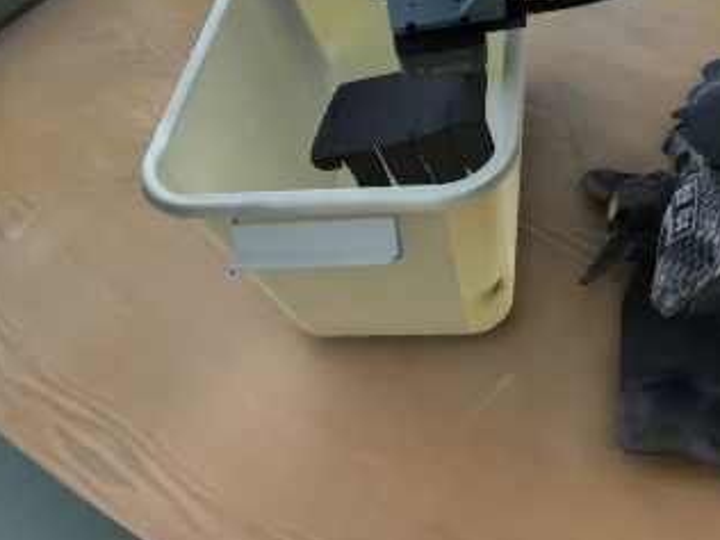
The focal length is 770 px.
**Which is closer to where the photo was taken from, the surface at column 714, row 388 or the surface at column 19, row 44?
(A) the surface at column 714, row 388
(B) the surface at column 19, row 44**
A

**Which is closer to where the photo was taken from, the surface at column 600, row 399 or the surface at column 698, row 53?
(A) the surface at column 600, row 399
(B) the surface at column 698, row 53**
A

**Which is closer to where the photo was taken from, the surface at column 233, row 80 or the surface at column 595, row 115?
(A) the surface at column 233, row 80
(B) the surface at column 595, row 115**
A

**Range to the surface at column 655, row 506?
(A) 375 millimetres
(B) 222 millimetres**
A

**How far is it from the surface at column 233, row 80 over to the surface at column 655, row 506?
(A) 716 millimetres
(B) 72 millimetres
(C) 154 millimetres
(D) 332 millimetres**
D

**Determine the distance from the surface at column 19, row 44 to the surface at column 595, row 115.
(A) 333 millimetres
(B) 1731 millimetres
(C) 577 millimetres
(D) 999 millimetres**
C

